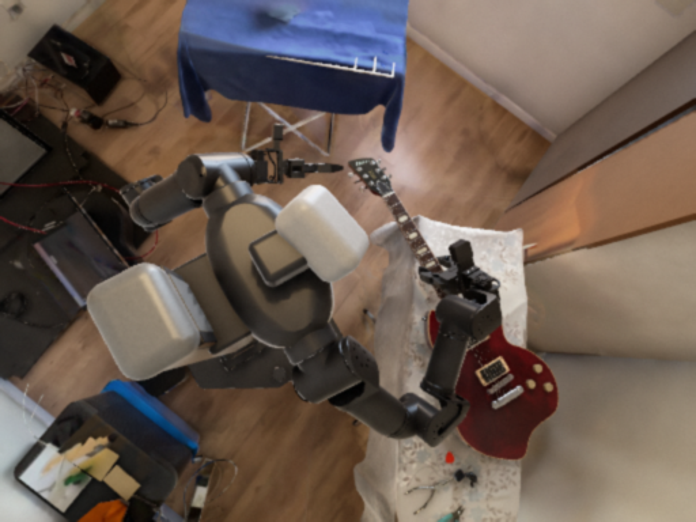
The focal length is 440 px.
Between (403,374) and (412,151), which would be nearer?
(403,374)

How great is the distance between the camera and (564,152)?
1.99 metres

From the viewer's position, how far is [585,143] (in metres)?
1.80

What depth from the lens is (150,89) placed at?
2232mm

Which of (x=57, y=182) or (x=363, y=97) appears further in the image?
(x=57, y=182)

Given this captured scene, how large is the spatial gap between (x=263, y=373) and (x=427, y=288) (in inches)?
33.15

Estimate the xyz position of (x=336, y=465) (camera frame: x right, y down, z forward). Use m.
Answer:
(-0.054, 0.948, 2.043)

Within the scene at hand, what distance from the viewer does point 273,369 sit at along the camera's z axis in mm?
1806

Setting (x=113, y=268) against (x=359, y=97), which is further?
(x=113, y=268)

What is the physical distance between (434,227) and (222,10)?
997 millimetres

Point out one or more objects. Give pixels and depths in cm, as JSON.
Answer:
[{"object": "blue plastic box", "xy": [155, 413], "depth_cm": 177.5}, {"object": "blue cloth", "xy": [219, 45], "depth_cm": 144.5}, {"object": "large black box", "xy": [151, 443], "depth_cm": 157.3}, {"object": "flat rectangular cards", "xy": [94, 464], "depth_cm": 143.9}, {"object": "black open laptop", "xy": [79, 263], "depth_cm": 188.8}]

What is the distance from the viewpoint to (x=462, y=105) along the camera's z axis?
2.41 metres

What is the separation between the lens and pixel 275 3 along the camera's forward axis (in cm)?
148.5

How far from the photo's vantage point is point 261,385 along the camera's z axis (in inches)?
70.43

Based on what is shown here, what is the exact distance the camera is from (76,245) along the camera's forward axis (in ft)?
6.23

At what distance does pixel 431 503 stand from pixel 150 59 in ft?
7.71

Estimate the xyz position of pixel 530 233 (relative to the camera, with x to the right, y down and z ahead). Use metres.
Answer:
(0.705, -0.107, 1.700)

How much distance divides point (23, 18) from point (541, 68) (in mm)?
2392
